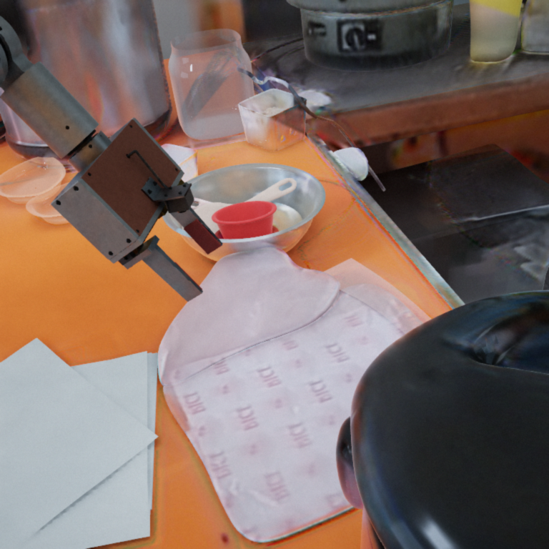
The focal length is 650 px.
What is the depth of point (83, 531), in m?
0.58
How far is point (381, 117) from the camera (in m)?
1.41
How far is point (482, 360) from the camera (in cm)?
38.2
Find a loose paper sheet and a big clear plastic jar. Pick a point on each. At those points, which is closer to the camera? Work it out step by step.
Loose paper sheet: pixel (116, 535), depth ≈ 57.5 cm
Big clear plastic jar: pixel (210, 95), depth ≈ 126.9 cm
Compare the depths: 57.5 < 126.9
Answer: loose paper sheet
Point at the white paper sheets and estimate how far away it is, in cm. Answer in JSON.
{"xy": [61, 459], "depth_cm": 65.4}
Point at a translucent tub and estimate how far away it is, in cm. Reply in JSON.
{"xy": [266, 119], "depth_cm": 120.7}
